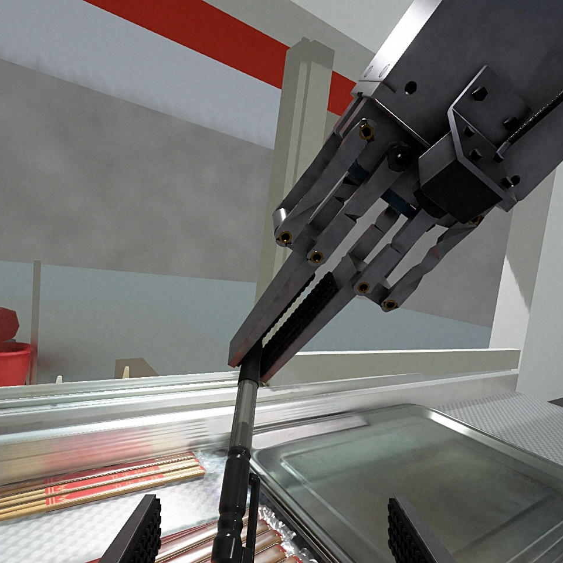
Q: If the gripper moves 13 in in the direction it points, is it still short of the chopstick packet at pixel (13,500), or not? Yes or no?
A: No
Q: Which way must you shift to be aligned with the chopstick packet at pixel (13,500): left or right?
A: Left
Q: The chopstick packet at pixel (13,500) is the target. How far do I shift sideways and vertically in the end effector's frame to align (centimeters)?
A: Left: 22.7 cm, then down: 9.1 cm
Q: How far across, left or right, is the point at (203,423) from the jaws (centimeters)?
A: Left: 8.1 cm
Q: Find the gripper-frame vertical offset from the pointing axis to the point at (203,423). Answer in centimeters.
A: Down: 6.8 cm
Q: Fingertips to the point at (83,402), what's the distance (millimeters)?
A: 317 mm
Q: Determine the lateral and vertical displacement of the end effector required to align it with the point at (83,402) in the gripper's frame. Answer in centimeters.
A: Left: 20.5 cm, then down: 2.8 cm
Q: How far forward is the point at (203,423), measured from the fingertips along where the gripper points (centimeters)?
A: 28.7 cm
